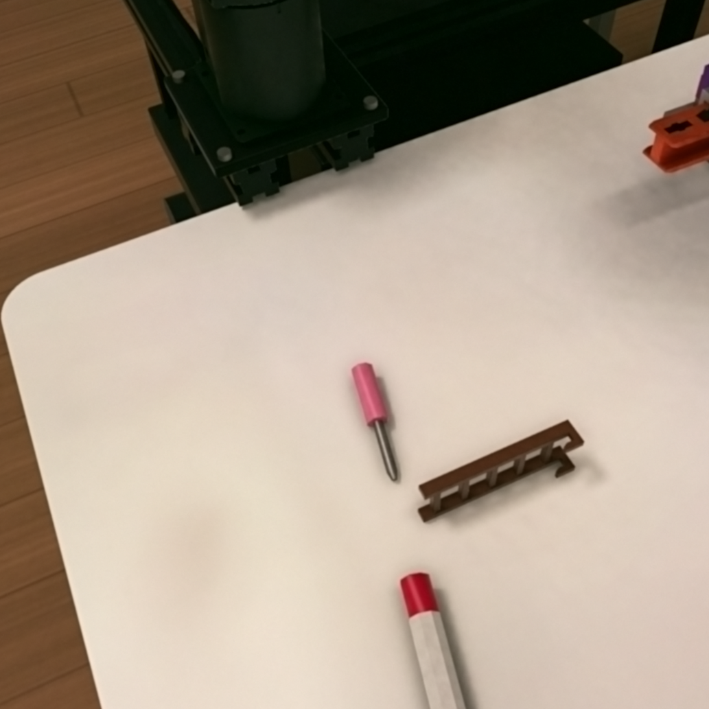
depth to the bearer at (700, 124): 0.475 meters.
the ladder at (543, 439) distance from viewpoint: 0.405 meters.
direct distance the bearer at (700, 124)–the spot at (134, 423): 0.365 meters.
measured depth of the spot at (55, 683): 1.103 meters.
the spot at (147, 659)/the spot at (634, 151) farther from lens: The spot at (634, 151).
